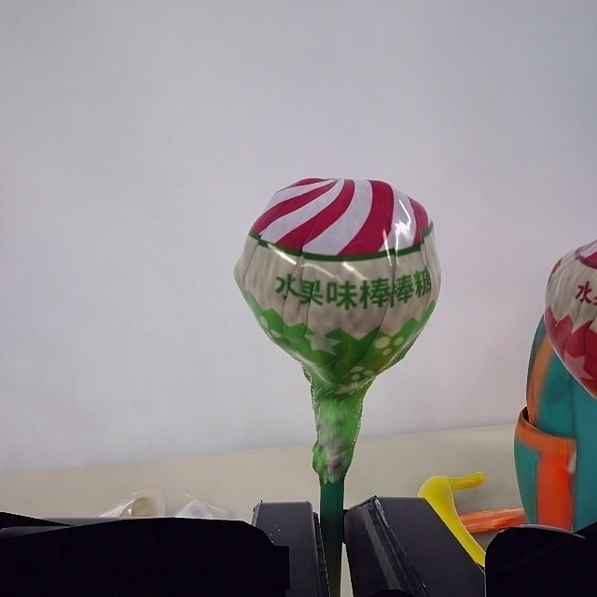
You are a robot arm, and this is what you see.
Looking at this photo, what's the depth of the green lollipop located at (313, 298)?
A) 11.3 centimeters
B) 5.3 centimeters
C) 3.6 centimeters
D) 7.7 centimeters
B
What's the z-distance of the surface at (325, 409) from the camera?
A) 3.1 centimeters
B) 0.7 centimeters
C) 1.5 centimeters
D) 6.7 centimeters
D
Checking: how far is the surface at (259, 465) from my camera right now?
A) 92.8 centimeters
B) 58.5 centimeters
B
closer one? the surface at (313, 397) / the surface at (128, 112)
A) the surface at (313, 397)
B) the surface at (128, 112)
A
